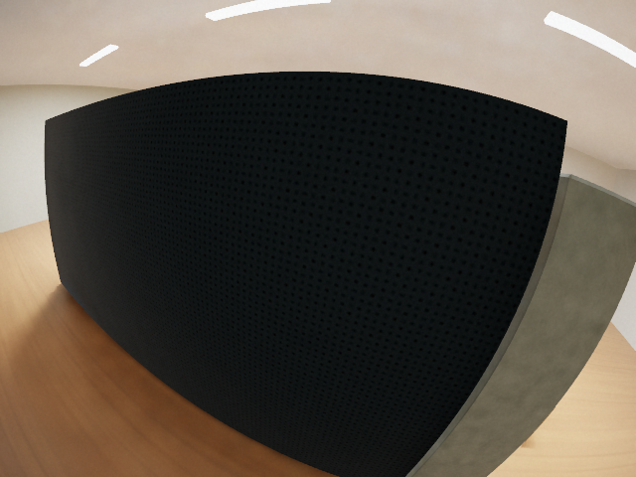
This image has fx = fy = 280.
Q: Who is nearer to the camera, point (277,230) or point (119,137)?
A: Point (277,230).
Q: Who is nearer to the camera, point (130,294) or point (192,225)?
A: Point (192,225).
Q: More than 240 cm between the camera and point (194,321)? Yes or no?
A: No.
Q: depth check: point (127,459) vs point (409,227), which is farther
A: Point (127,459).
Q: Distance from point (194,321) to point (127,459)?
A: 106.1 cm.
